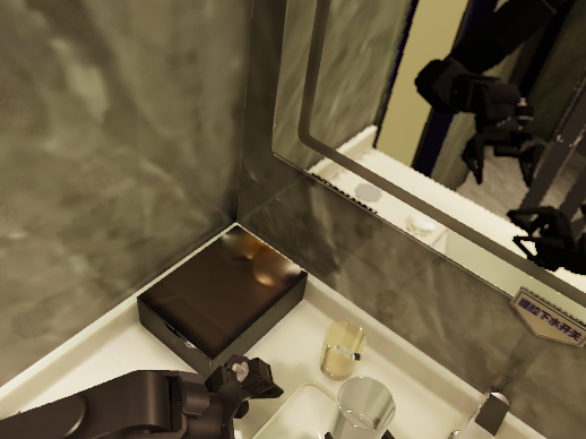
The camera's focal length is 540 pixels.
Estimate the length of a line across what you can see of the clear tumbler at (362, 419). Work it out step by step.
Real size ≈ 6.5 cm
Endpoints: (332, 410), (387, 427)
Size in pixels = √((387 - 332)² + (427 - 410)²) = 58 px
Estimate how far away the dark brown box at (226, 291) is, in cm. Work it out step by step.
Real size ≈ 26.3 cm
Endpoints: (167, 347), (272, 249)
Size in pixels = √((272 - 167)² + (347 - 249)²) = 144 px
Distance from the camera = focal length · real size / size in pixels = 540 · 26.3 / 144 = 98.6 cm
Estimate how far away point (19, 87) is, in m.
0.571
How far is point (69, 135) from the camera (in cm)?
65.6
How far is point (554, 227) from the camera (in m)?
0.642
